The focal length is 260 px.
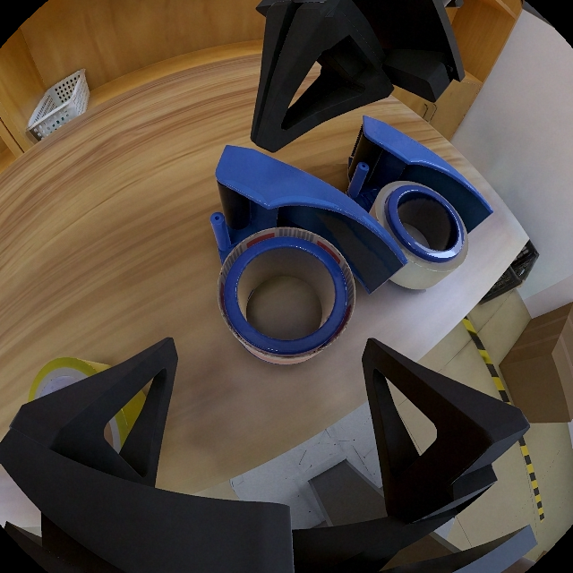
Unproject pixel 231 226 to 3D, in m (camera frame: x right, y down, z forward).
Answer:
(-0.045, -0.049, 0.202)

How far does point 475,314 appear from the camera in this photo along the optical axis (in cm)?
102.2

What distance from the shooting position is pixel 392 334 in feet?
0.63

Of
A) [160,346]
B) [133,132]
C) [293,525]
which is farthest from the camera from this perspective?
[293,525]

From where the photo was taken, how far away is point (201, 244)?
0.21 metres

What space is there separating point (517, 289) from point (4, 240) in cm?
199.1

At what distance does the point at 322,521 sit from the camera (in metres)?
0.50

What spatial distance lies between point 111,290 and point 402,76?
25.4cm

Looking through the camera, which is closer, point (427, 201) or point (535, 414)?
point (427, 201)

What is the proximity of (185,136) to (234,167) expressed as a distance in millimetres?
170

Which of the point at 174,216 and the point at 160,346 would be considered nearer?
the point at 160,346

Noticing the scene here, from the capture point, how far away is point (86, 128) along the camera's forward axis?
0.905 ft

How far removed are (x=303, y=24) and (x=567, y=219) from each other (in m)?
1.47

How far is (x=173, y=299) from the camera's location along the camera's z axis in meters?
0.19

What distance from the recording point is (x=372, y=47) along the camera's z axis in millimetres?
76

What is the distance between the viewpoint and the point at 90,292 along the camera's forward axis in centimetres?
18.4

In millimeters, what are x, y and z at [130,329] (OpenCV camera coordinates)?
(-125, 34, 177)
